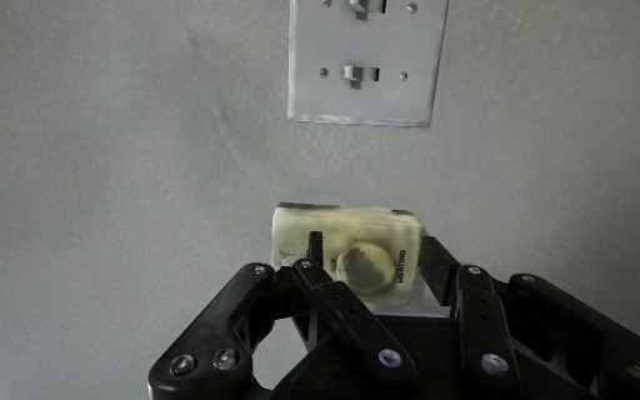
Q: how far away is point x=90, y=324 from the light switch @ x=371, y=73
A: 13.9 in
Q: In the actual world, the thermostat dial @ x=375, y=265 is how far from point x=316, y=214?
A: 2.3 in
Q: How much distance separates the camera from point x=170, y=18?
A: 8.3 in
